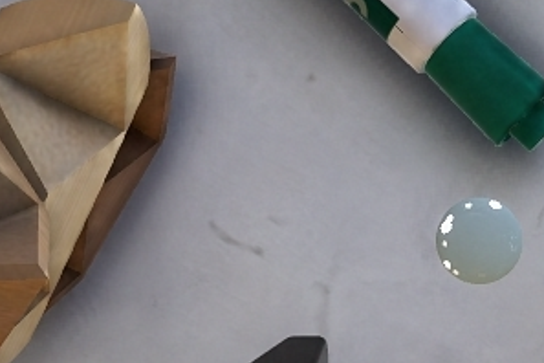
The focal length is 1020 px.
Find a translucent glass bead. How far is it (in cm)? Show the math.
Position in the image: (489, 239)
Edges: (435, 241), (522, 241)
Size in the image = 522 - 435 = 87 px
Actual size ≈ 1.8 cm
Distance from the camera = focal length · actual size / size in the image = 1020 · 1.8 / 87 = 21.1 cm
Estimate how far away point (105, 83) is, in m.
0.191
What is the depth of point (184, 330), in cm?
21.6
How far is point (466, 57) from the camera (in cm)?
20.8
